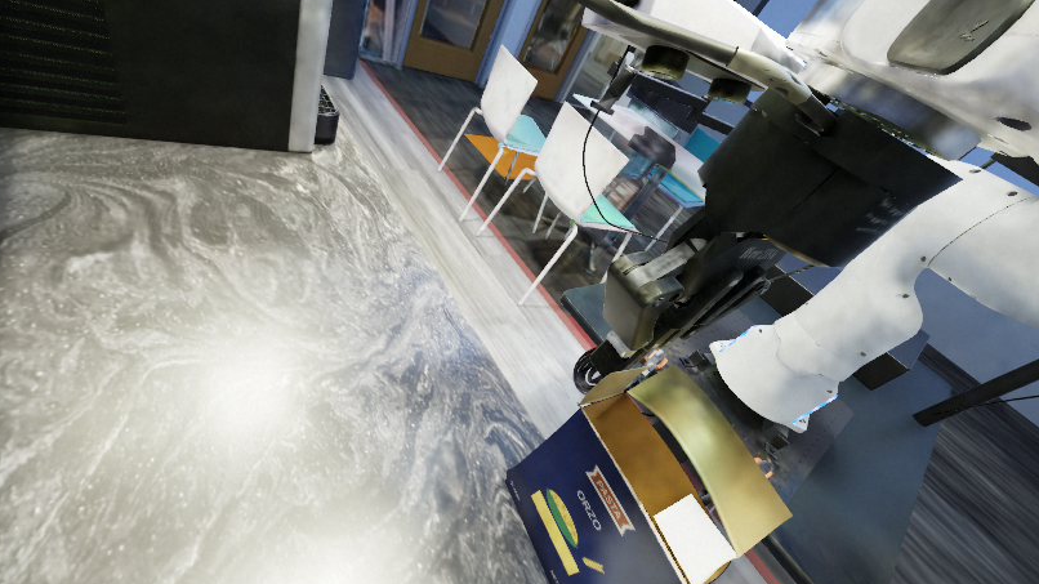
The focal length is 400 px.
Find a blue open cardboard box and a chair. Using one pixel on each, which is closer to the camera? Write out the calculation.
Blue open cardboard box: pixel (619, 499), depth ≈ 24.6 cm
Chair: pixel (570, 182), depth ≈ 174.7 cm
Comparison: 24.6 < 174.7
Closer to the camera: blue open cardboard box
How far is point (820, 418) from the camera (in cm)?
76.8
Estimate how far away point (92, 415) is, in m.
0.27
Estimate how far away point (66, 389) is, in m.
0.28
